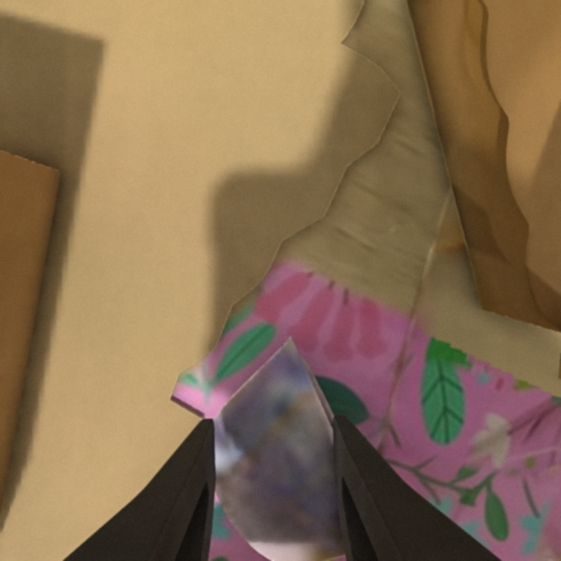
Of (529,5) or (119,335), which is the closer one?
(529,5)

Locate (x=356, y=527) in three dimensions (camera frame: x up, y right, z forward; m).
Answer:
(-0.055, 0.017, 0.091)

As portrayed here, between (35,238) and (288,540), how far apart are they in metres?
0.116

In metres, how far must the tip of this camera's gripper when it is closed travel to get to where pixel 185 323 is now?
0.052

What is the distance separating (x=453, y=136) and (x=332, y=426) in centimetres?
9.8

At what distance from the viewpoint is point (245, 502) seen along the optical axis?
10.7cm

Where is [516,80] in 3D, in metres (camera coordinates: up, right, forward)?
(0.045, 0.053, 0.090)

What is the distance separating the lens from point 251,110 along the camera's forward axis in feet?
0.445

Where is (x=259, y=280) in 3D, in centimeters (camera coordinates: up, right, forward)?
(0.0, -0.7, 14.0)

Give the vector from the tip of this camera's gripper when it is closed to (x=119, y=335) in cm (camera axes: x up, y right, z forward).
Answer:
(2.2, -5.4, 3.2)

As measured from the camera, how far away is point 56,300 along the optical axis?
139 millimetres

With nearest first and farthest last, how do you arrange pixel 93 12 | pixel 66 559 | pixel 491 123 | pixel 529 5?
pixel 66 559
pixel 529 5
pixel 491 123
pixel 93 12

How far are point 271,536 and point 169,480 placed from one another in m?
0.047

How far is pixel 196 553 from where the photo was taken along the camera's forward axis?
0.087m

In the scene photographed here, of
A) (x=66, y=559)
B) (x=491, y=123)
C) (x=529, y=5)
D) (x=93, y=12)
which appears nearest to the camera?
(x=66, y=559)

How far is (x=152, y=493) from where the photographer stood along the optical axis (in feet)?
0.235

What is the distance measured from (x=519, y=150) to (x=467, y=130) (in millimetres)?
31

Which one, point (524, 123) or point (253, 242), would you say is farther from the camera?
point (253, 242)

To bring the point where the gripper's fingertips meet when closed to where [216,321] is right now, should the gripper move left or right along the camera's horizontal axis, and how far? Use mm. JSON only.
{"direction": "left", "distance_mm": 21}

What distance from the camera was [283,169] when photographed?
0.137 m

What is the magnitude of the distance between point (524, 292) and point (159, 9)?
14.3 centimetres

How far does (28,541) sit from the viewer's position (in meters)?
0.146

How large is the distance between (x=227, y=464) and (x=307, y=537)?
2.9 cm

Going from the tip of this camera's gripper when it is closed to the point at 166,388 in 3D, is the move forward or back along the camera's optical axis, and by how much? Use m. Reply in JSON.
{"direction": "forward", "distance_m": 0.034}

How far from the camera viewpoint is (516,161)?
96mm

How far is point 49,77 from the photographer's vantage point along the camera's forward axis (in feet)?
0.437

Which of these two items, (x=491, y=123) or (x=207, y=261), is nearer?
(x=491, y=123)
